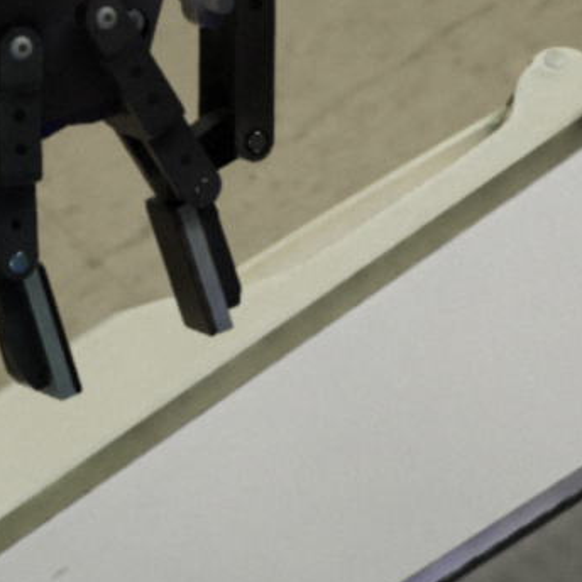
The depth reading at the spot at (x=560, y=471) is 1.3 m.
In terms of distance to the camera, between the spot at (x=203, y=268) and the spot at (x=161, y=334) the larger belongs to the spot at (x=161, y=334).
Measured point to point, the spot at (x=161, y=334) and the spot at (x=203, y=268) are 0.2 m apart.
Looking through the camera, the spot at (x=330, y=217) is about 1.4 m away.
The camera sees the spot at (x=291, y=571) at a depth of 1.3 m.
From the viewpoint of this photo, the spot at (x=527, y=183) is 1.4 m away.
